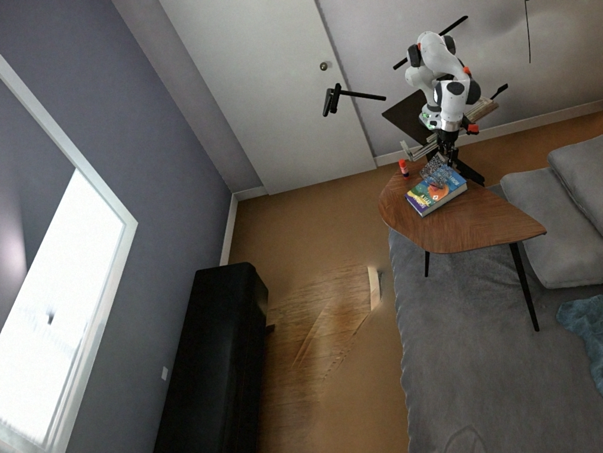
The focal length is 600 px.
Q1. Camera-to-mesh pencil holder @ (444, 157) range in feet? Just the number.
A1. 8.4

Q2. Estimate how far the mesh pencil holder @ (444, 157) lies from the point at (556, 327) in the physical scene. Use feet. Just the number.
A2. 2.8

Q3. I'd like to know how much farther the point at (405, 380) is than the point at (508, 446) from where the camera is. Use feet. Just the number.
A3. 1.4

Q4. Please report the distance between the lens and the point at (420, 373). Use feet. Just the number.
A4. 8.6

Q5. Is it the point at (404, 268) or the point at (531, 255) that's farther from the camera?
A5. point at (404, 268)

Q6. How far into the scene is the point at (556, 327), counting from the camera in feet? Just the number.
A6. 8.3

